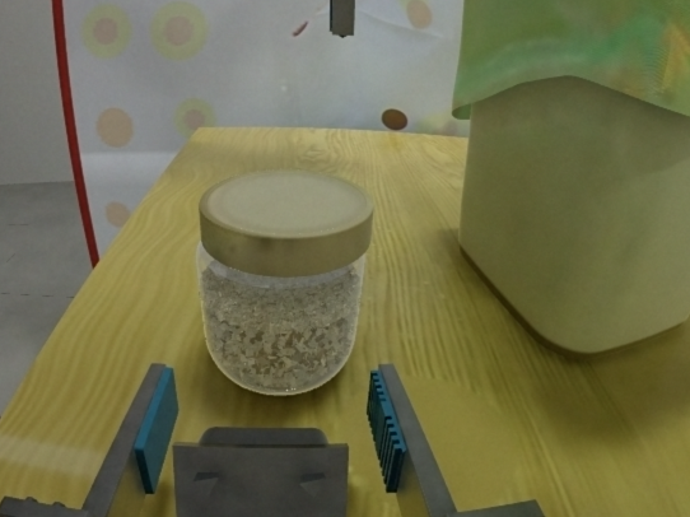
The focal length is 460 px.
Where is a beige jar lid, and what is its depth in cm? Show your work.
Position in the image: (252, 204)
Opposite edges: (200, 223), (373, 223)
Apparent size = 373 − 200 = 173 px
Physical size ≈ 7.6 cm
Depth = focal length × physical size / apparent size = 460 × 7.6 / 173 = 20.2 cm
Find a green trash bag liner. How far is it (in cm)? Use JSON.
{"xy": [684, 3], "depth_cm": 12.4}
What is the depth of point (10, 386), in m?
1.19
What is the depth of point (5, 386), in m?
1.19
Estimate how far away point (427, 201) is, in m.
0.47
